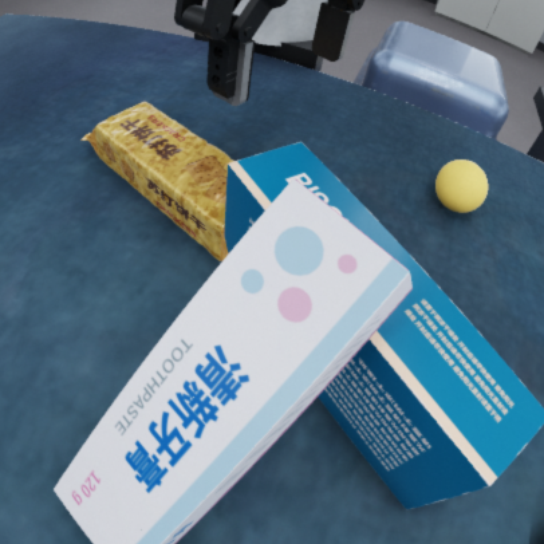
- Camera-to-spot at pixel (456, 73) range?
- 48.9 cm.
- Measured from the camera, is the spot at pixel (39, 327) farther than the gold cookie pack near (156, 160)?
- No.
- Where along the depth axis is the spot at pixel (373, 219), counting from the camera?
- 21.4 cm.
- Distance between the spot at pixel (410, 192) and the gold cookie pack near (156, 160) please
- 22.3 cm.
